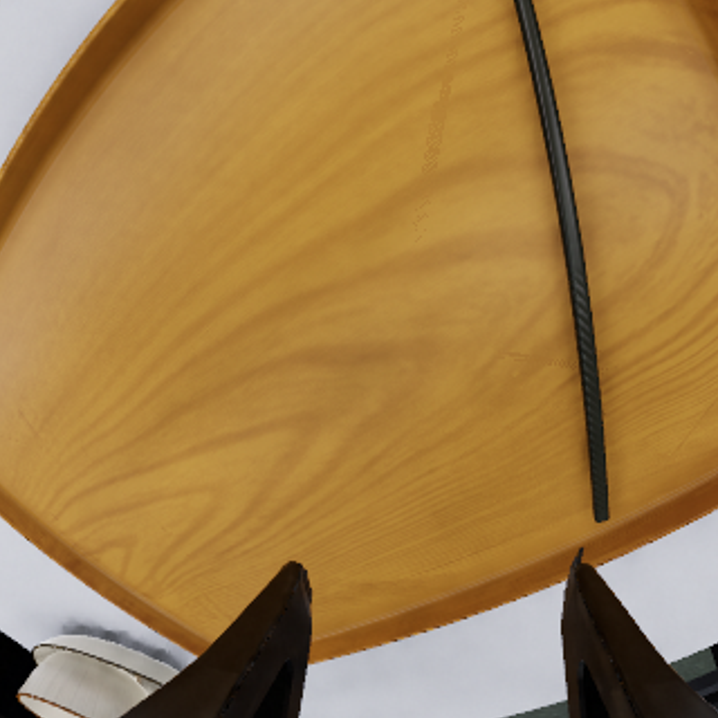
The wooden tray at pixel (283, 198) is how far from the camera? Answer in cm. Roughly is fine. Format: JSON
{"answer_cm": 14}
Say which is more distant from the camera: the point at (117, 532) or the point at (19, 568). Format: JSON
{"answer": "point at (19, 568)"}
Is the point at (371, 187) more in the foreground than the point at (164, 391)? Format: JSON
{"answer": true}
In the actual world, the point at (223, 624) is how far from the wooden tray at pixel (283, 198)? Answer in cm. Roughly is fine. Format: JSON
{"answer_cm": 25}
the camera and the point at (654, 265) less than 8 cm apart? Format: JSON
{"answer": false}
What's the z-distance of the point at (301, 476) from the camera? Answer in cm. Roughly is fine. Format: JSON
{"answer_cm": 20}
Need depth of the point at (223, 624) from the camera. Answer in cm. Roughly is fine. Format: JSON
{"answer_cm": 28}
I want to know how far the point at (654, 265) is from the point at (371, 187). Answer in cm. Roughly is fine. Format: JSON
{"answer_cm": 9}
